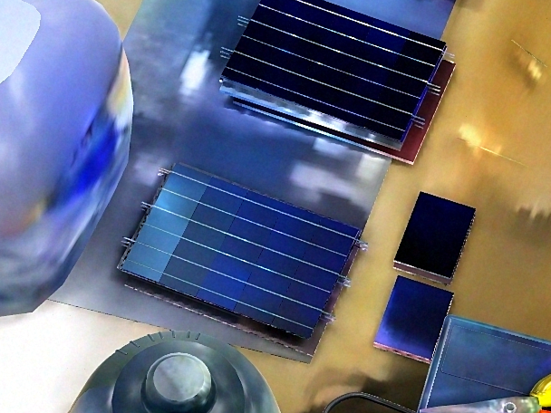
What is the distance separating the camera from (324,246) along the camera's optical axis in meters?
1.81

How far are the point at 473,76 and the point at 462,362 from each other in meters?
0.35

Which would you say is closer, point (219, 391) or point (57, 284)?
point (219, 391)

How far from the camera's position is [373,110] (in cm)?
186.9

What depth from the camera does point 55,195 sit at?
66.13 inches

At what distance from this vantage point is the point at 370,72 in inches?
74.40

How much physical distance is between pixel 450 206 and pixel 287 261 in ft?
0.48

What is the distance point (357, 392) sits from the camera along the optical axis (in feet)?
5.68

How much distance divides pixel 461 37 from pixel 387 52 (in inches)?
3.22

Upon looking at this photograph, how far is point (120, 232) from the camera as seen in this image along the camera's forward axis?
182.4cm

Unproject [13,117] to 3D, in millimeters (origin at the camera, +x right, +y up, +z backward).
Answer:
(-189, 64, -1634)

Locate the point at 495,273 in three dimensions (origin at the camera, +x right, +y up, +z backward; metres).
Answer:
(0.176, -0.054, -1.819)

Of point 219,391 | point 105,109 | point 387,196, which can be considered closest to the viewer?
point 219,391

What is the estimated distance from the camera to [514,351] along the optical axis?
1.66 metres

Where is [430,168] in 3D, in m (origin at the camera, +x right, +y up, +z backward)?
(0.128, 0.031, -1.872)

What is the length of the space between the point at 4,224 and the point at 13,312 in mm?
116

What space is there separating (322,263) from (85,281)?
0.19 metres

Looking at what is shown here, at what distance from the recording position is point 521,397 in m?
1.63

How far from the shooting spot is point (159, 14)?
1946mm

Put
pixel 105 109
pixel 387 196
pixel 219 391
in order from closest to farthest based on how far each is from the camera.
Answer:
1. pixel 219 391
2. pixel 105 109
3. pixel 387 196

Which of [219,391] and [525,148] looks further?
[525,148]

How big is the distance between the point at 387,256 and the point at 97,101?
0.28 m

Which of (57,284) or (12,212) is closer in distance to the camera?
(12,212)
